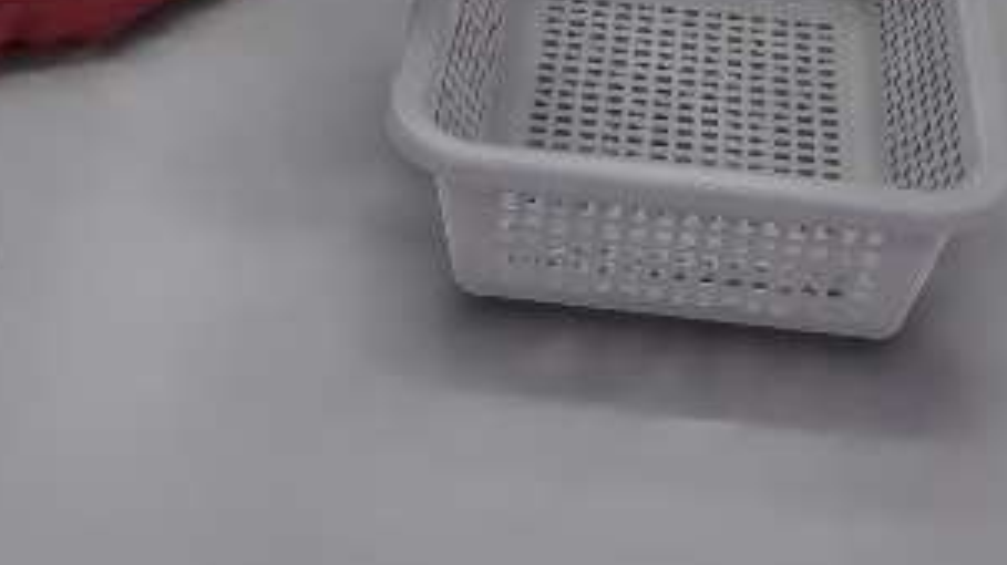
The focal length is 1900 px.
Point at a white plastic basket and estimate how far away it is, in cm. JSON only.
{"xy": [945, 88], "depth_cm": 88.5}
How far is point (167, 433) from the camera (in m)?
0.799
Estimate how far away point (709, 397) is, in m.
0.840
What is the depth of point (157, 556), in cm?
74.8
